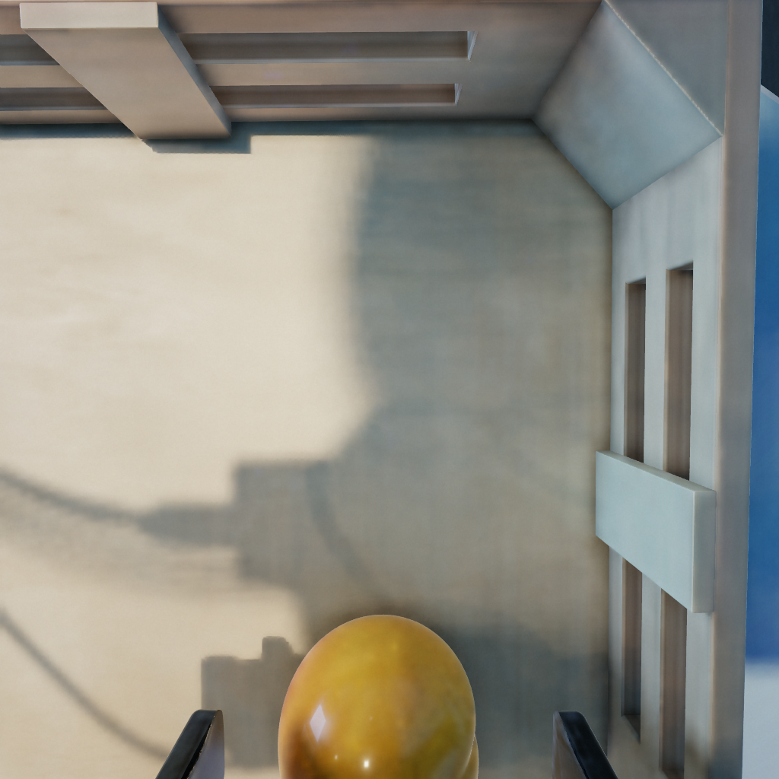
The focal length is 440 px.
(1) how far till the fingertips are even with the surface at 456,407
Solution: 3.1 cm
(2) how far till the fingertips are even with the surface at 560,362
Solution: 3.2 cm
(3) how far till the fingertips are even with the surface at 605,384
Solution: 3.2 cm
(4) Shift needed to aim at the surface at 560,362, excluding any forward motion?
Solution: 5.9 cm right, 9.8 cm up
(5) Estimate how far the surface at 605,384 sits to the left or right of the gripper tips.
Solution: 7.6 cm right
